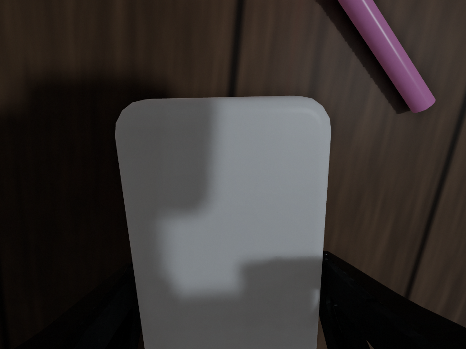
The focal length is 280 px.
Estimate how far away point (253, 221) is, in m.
0.079
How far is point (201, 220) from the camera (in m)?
0.078
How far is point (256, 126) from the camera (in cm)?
7.2
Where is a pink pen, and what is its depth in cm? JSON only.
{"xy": [395, 56], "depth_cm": 9.3}
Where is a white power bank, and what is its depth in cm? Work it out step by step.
Location: (236, 219)
Edges: (127, 222), (324, 222)
Span in pixels = 324 − 127 = 197 px
Physical span ≈ 5.7 cm
Distance from the camera = focal length × physical span / span in pixels = 280 × 5.7 / 197 = 8.1 cm
